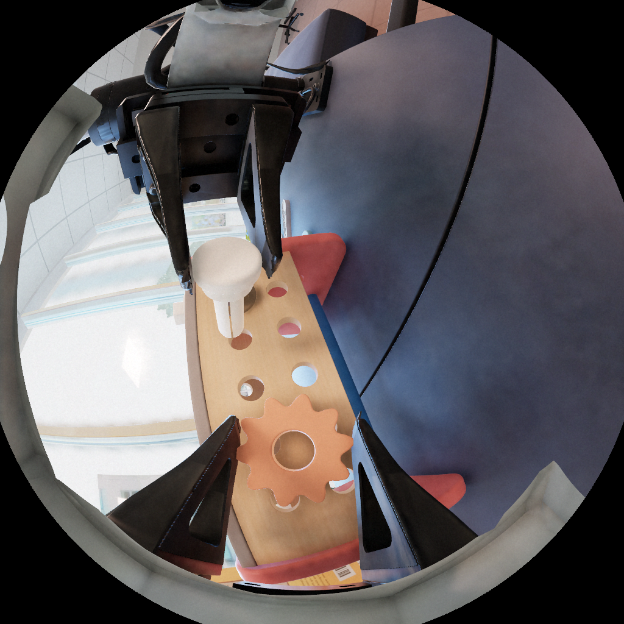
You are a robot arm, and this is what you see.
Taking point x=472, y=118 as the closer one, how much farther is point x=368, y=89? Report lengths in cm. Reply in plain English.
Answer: About 6.0 cm further away.
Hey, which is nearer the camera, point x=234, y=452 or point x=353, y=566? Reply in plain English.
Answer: point x=234, y=452
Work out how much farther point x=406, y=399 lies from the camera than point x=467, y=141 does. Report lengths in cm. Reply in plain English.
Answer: That's about 8.5 cm.
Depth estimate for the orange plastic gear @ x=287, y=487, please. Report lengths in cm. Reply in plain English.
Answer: The depth is 7.7 cm.
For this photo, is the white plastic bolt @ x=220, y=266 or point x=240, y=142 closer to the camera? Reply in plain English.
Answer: The white plastic bolt @ x=220, y=266 is the nearer one.
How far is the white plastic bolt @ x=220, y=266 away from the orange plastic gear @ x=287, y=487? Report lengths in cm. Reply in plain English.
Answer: About 9.3 cm apart.
